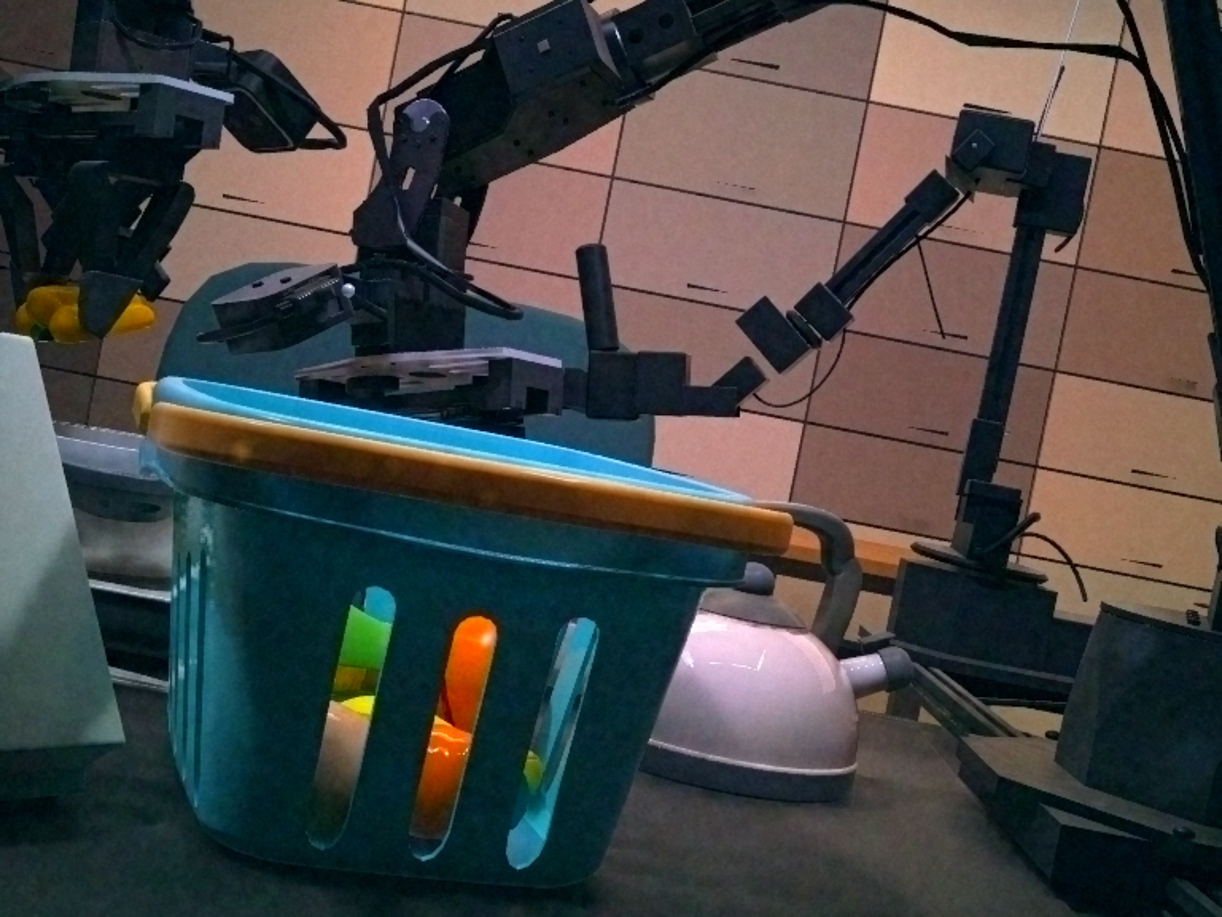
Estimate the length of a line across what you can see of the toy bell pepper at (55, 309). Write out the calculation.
Actual size ≈ 2.7 cm
Endpoints: (53, 286), (58, 341)
Size in pixels = sqrt((58 - 53)^2 + (341 - 286)^2) = 55 px
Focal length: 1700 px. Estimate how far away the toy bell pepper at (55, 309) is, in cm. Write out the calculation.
Depth = focal length * actual size / size in pixels = 1700 * 2.7 / 55 = 83.5 cm
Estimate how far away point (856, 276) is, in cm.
124.6
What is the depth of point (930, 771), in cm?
86.6
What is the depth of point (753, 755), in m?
0.713
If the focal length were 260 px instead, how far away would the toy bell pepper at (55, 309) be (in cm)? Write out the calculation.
Depth = focal length * actual size / size in pixels = 260 * 2.7 / 55 = 12.8 cm
